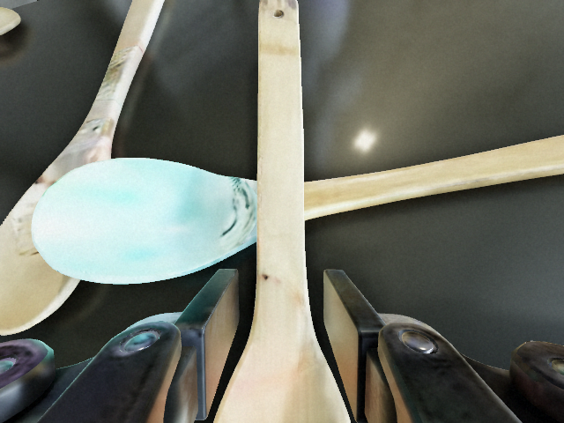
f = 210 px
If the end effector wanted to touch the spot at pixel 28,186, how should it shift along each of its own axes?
left 160 mm; up 44 mm; forward 53 mm
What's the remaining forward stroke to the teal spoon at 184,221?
30 mm
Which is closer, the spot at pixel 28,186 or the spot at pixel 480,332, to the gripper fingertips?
the spot at pixel 480,332
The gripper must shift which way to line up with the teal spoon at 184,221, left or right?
left
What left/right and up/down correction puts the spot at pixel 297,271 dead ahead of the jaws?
right 7 mm; up 6 mm
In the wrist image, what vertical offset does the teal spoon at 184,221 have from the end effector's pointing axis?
up 25 mm
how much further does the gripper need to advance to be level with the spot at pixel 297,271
8 mm
